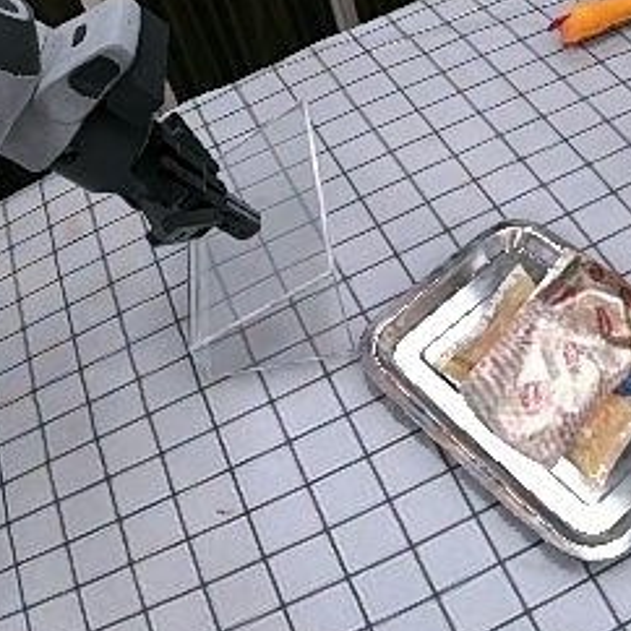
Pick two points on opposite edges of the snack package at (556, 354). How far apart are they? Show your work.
Real size ~ 8.4 cm
Edge pixels: (511, 319), (607, 394)
Size in the image = sqrt((607 - 511)**2 + (394 - 319)**2) = 122 px
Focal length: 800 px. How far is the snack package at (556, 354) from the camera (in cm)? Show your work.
Distance from the camera = focal length * real size / size in the image = 800 * 8.4 / 122 = 55.1 cm
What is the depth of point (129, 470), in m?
0.601
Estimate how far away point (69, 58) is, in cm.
45.4
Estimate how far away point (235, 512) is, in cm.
56.0
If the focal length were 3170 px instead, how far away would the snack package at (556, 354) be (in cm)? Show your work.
Distance from the camera = focal length * real size / size in the image = 3170 * 8.4 / 122 = 218.3 cm
